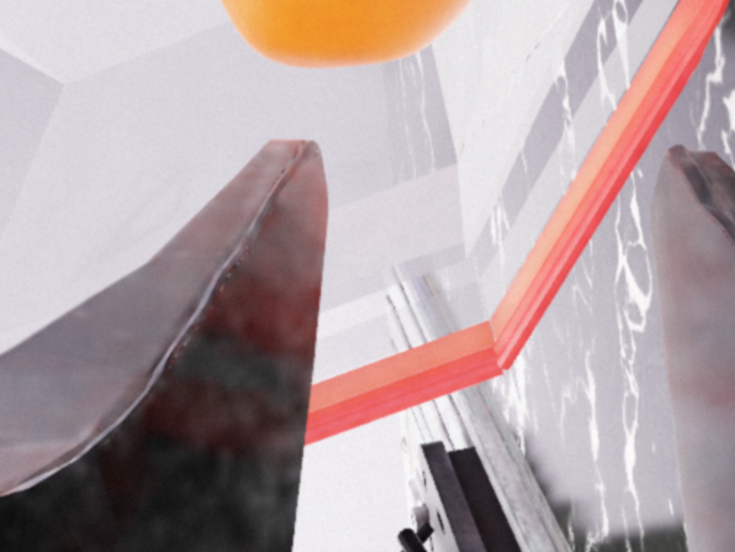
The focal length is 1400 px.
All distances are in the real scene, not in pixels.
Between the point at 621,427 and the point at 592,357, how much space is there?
0.086 ft

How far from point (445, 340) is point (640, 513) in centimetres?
15.3

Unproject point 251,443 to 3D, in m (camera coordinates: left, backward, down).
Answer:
(0.009, -0.117, 0.014)

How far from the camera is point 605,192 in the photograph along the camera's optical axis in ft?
0.698

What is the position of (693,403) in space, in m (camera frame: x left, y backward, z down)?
(-0.031, -0.131, 0.012)

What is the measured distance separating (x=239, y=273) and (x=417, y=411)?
0.671m

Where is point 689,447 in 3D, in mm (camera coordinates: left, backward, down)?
(-31, -134, 17)

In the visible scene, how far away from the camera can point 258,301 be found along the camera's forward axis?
118mm

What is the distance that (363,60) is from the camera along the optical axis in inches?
11.62

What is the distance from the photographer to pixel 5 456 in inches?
2.89

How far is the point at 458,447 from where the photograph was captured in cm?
65.5

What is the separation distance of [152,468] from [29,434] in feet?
0.037

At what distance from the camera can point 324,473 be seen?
89.1 centimetres

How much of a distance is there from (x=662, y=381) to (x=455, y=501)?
0.257 m

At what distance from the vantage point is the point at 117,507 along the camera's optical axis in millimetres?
81

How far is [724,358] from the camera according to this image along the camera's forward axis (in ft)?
0.385

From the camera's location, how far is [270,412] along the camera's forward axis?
125 millimetres

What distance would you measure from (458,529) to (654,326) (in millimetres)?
248
